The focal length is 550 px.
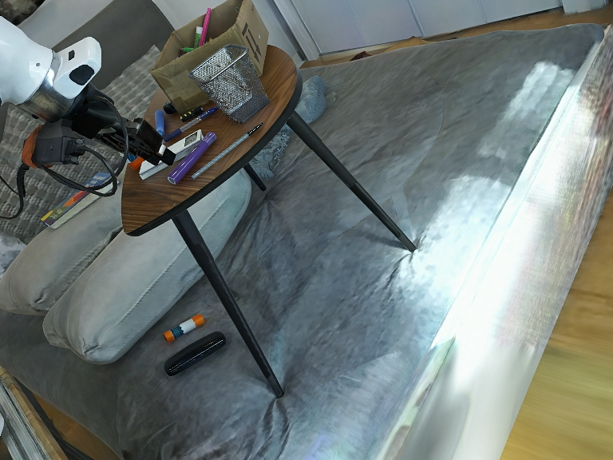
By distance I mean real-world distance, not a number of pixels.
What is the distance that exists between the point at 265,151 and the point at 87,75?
114.3cm

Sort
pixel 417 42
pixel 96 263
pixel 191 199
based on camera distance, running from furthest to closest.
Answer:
pixel 417 42 → pixel 96 263 → pixel 191 199

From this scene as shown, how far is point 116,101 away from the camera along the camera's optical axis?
2399 millimetres

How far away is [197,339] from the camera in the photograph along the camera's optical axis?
1328 mm

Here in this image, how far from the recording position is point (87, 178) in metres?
2.15

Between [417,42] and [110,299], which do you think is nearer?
[110,299]

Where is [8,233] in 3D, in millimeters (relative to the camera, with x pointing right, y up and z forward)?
(-1162, -14, 2125)

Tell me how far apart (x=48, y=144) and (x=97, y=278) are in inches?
29.90

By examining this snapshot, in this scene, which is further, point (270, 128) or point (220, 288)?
point (220, 288)

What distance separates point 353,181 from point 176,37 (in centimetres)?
53.1

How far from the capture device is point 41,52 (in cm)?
71.0

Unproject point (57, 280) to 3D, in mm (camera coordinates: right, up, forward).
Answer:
(-681, -138, 1488)

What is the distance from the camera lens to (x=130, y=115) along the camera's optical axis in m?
2.35

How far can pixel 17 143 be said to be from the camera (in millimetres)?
2226

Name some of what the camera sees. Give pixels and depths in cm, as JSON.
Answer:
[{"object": "grey mesh pen cup", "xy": [246, 113], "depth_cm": 97.7}, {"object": "glue stick", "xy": [185, 329], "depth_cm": 138.6}, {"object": "book", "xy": [65, 210], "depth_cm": 164.3}]

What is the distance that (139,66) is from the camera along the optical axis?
2.51m

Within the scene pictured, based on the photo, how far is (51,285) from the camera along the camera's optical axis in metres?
1.48

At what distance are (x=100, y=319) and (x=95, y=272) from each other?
147 millimetres
